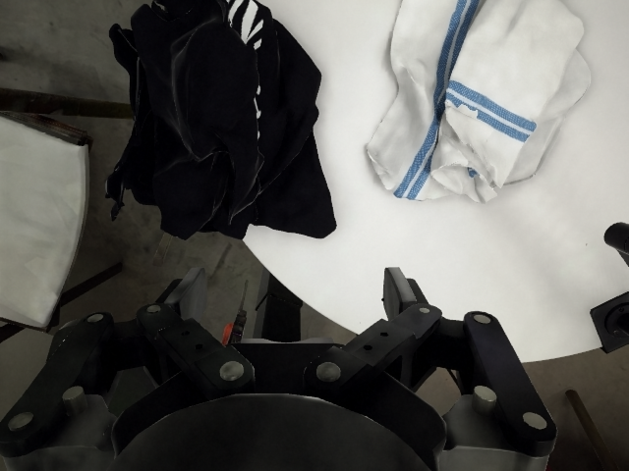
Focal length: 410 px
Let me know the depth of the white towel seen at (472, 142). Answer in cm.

47.0

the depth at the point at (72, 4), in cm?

107.5

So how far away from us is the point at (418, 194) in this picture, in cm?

49.5

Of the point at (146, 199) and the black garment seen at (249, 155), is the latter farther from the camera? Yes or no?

no

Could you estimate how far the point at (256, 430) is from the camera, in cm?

6.6

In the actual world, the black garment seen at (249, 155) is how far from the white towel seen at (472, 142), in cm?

25.2

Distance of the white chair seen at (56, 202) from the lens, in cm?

81.6

